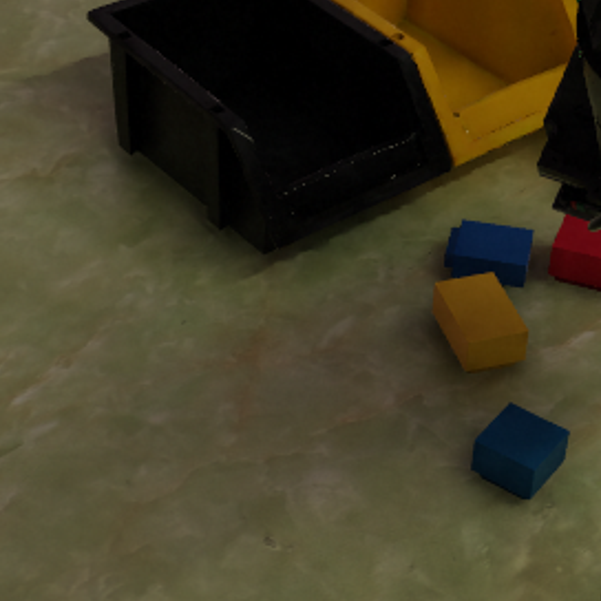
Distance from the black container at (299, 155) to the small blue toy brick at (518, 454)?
roughly 28.0 cm
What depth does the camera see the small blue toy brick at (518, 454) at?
Its depth is about 71.6 cm.
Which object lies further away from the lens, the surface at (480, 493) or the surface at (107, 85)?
the surface at (107, 85)
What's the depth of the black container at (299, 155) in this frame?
Estimated at 93.0 cm.
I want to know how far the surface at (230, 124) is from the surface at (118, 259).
Estimated: 10.0 cm.
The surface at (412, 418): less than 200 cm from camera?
Yep.
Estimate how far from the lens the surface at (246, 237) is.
I'd say 86.7 cm.
